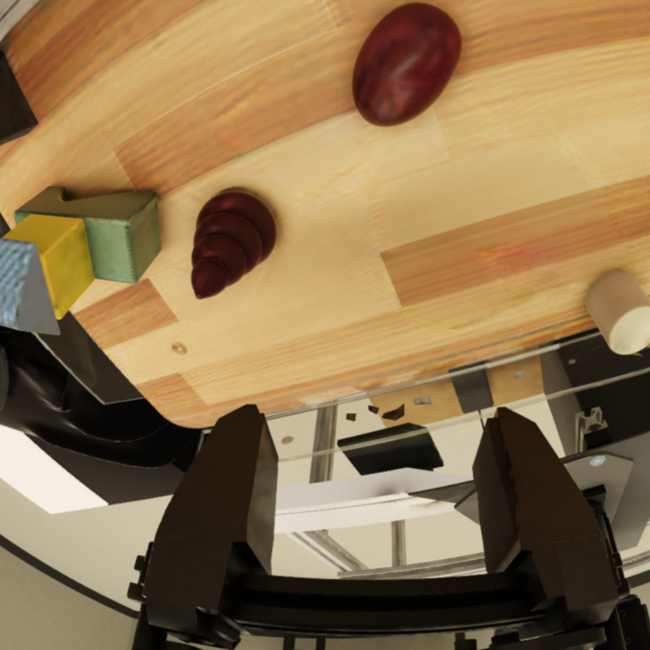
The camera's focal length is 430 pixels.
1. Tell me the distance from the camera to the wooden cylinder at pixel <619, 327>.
15.3 centimetres, roughly.
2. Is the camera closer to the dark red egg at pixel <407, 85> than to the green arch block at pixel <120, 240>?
yes
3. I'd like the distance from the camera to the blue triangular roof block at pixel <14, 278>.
The blue triangular roof block at pixel <14, 278> sits about 11.7 centimetres away.
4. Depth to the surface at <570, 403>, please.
It's about 48.4 centimetres away.
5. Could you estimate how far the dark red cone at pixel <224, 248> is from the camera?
The camera is 14.3 centimetres from the dark red cone at pixel <224, 248>.
